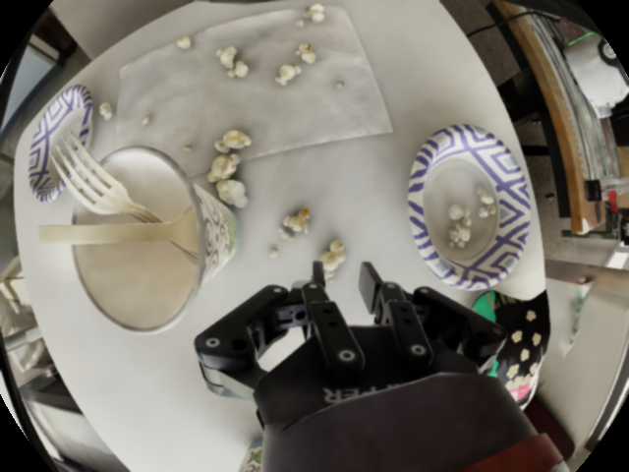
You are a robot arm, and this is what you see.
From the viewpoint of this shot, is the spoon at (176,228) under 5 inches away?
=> no
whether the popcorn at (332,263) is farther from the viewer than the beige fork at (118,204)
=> yes
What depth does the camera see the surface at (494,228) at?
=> About 8.2 inches from the camera.
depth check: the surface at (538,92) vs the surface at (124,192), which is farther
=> I think the surface at (538,92).
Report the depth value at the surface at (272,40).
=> Somewhere near 7.5 inches.
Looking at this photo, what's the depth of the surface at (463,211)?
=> Depth: 7.6 inches.
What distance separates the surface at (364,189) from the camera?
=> Somewhere near 8.0 inches.
